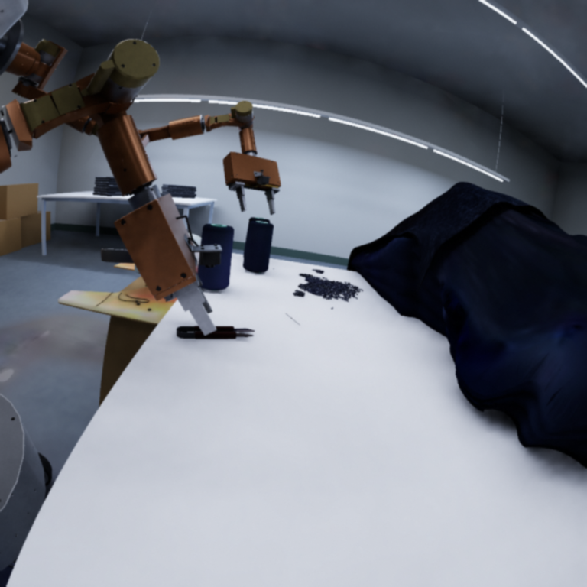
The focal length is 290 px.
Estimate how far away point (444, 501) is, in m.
0.165
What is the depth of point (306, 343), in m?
0.390
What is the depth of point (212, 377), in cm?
28.3
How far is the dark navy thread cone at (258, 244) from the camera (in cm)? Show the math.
Physical size: about 11.7 cm
Edges: (254, 272), (262, 221)
Apparent size = sqrt((262 - 254)^2 + (272 - 221)^2) = 52 px
Depth = focal length * physical size / apparent size = 290 * 11.7 / 52 = 65.2 cm
